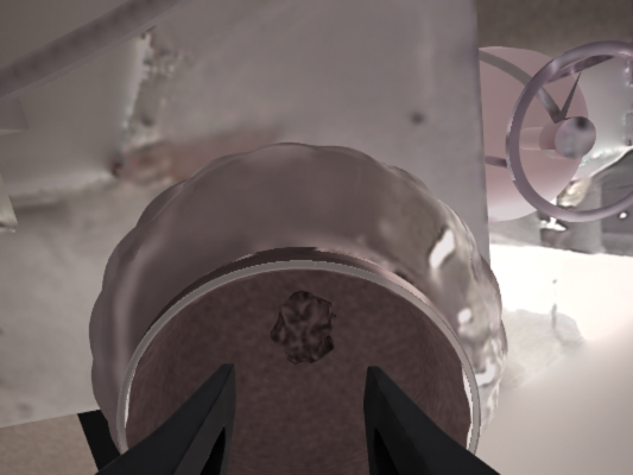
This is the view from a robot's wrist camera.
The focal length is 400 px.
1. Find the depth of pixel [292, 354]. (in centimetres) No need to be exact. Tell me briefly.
The camera sees pixel [292, 354] at a depth of 13 cm.
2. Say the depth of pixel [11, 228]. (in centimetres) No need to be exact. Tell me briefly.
Pixel [11, 228] appears at a camera distance of 21 cm.
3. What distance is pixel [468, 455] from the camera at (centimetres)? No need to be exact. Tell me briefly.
In camera coordinates, pixel [468, 455] has a depth of 6 cm.
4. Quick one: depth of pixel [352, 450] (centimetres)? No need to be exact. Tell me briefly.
Pixel [352, 450] lies at roughly 16 cm from the camera.
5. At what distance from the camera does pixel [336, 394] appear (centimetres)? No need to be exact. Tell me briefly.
Seen from the camera, pixel [336, 394] lies at a depth of 15 cm.
